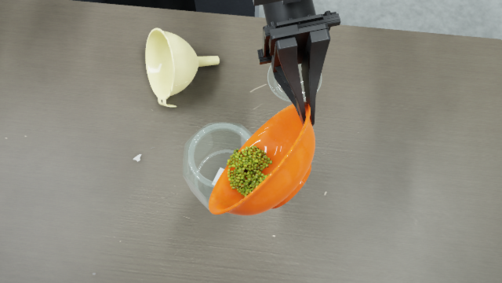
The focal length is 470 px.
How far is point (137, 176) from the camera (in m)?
0.79
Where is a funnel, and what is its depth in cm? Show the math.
Position in the image: (179, 71)
Endpoints: (157, 100), (187, 42)
Size in the image = √((187 − 157)² + (100 − 42)²) = 65 px
Actual size ≈ 11.3 cm
Distance from the camera = focal length × actual size ÷ size in the image = 470 × 11.3 ÷ 65 = 81.7 cm
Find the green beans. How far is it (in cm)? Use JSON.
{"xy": [232, 185], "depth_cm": 61.9}
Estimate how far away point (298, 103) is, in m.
0.54
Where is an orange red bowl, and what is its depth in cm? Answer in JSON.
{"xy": [292, 163], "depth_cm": 50.7}
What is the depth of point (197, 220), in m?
0.76
